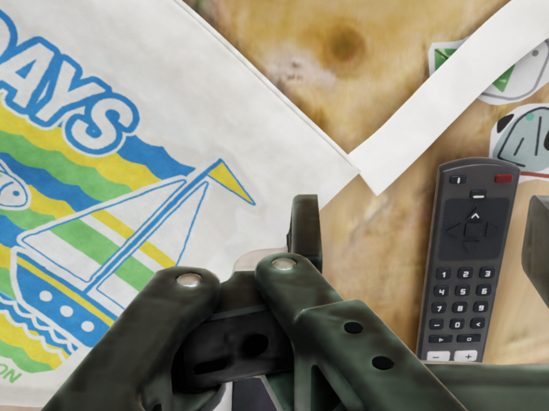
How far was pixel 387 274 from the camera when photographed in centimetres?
32.8

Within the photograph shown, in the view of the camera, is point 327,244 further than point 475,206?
Yes

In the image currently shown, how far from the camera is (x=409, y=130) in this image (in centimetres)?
26.5

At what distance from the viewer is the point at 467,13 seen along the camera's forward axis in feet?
0.845

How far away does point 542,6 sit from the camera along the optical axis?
247 mm

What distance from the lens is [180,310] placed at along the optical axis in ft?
0.346

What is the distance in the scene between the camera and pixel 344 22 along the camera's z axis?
259 mm

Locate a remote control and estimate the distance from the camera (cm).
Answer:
(449,285), 31.1 cm

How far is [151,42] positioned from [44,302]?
0.527 ft

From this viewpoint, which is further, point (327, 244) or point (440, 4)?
point (327, 244)

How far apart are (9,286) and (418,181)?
22.1 cm

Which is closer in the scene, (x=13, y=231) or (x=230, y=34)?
(x=230, y=34)

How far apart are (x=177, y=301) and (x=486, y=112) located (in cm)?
21.7

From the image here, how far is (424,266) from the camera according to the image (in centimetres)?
32.5

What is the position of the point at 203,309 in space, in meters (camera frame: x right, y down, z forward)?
(-0.013, 0.019, 0.109)

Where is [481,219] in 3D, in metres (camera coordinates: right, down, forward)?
(0.099, 0.007, 0.290)

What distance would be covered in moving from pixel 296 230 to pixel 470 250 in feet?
0.610

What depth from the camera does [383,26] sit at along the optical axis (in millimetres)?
260
